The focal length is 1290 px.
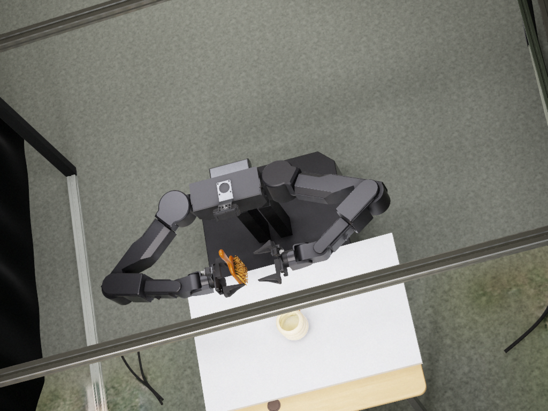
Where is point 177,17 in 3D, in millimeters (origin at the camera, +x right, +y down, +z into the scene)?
(-462, -900, 6172)

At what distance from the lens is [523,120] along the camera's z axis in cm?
552.2

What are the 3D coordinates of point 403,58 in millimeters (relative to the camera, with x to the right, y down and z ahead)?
(581, -660, 5777)

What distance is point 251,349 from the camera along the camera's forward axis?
472.4cm

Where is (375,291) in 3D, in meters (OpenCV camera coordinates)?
(0.368, 0.313, 4.675)

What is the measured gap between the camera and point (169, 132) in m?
5.961

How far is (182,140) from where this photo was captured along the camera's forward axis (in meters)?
5.930

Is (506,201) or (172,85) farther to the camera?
(172,85)

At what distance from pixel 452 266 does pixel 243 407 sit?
62.49 inches

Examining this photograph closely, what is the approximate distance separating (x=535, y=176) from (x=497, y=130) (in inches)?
10.58

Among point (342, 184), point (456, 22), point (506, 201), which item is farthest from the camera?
point (456, 22)

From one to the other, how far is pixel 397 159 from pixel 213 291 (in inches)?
53.95

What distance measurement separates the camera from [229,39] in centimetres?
605.1

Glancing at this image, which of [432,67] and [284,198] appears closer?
[284,198]

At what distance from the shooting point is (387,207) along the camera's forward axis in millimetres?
4500

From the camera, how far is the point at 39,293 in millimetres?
5848

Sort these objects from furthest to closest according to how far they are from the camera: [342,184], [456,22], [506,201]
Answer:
[456,22], [506,201], [342,184]

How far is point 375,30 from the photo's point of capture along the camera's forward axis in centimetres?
586.2

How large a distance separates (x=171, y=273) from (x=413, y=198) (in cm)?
111.7

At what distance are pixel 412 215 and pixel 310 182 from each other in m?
1.047

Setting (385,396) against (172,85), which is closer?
(385,396)

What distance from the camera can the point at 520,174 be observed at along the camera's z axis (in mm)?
5440

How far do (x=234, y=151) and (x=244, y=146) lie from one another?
0.173ft
